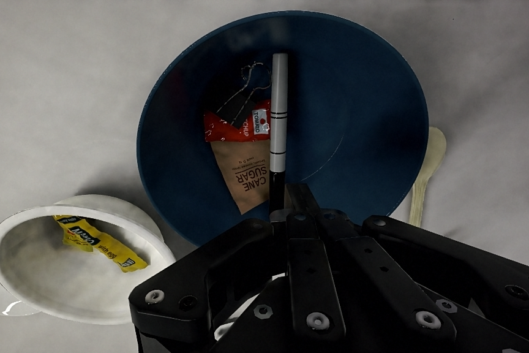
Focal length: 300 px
Is it an upward or downward move in the gripper's image to point at the binder clip near column 231, row 103?

Should be up.

Determine how far the end effector tips are from the yellow sachet near column 97, row 241. Measure in centimetres.

20.2 cm from the fingertips.

For alignment with the binder clip near column 231, row 103, is a left correction of the hand required? Write 1 for yes and 0 for no.

1

remaining gripper advance to the felt pen near column 277, row 154, in centimetres?

About 5.8 cm along the axis.

Determine how far the end effector tips are from the spot at pixel column 480, row 204. Measure in centimetres.

23.7 cm away.

